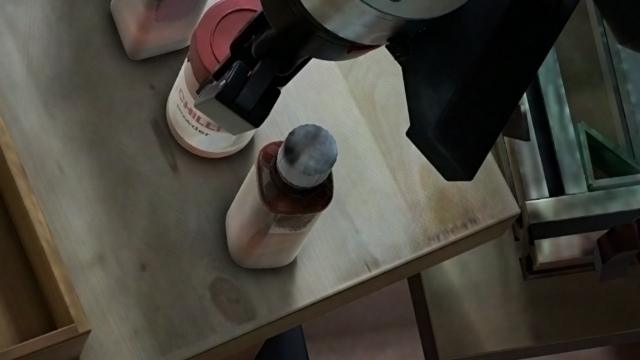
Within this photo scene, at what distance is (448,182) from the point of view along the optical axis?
5.246 ft

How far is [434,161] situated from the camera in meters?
1.333

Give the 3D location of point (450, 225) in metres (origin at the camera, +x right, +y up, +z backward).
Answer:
(0.074, -0.026, -1.591)

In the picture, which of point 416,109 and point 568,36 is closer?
point 416,109

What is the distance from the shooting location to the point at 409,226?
1.585m

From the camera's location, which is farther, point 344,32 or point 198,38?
point 198,38

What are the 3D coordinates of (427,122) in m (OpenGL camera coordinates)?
(0.050, 0.027, -1.317)

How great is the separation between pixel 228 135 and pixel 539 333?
0.264 m

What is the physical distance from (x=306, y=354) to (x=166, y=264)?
87.8 cm

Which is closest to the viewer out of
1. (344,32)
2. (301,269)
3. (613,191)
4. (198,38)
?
(344,32)

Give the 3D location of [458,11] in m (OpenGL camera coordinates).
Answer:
(0.066, 0.080, -1.338)

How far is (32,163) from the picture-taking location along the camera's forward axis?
155.3 centimetres

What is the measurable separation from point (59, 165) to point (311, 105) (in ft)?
0.492

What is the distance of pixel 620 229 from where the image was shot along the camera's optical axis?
5.239 ft

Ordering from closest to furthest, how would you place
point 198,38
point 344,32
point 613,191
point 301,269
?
point 344,32 → point 198,38 → point 301,269 → point 613,191

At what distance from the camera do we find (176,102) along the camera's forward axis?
5.060ft

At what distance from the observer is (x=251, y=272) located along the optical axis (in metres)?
1.557

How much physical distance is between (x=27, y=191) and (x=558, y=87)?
369mm

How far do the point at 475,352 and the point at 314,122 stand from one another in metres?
0.185

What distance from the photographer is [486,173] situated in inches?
63.21

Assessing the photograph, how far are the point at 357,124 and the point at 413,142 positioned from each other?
0.893 ft

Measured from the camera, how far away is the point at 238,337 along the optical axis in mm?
1545
